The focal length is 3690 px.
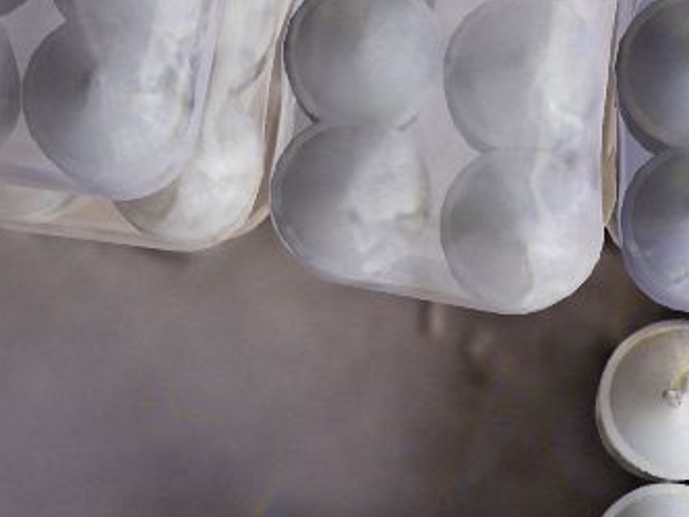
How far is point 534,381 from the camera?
0.925m

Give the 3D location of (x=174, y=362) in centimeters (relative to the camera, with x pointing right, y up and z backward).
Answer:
(-4.3, -2.6, -92.6)

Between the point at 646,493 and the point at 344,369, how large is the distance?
87 millimetres

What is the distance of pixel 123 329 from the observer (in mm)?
927

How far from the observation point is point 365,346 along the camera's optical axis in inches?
36.47

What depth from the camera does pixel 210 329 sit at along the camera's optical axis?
0.927 meters

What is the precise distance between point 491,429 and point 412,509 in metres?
0.028

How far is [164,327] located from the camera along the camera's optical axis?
36.50 inches

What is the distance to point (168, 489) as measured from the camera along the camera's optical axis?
0.922 metres

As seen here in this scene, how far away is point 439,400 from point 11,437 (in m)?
0.108

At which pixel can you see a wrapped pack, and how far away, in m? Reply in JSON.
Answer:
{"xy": [491, 34], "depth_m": 0.845}

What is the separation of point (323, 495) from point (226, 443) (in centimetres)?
2.8

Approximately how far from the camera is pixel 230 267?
929 millimetres

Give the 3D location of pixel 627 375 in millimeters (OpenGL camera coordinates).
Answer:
(68, -28, -887)

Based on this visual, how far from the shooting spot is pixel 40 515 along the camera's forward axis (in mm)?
921
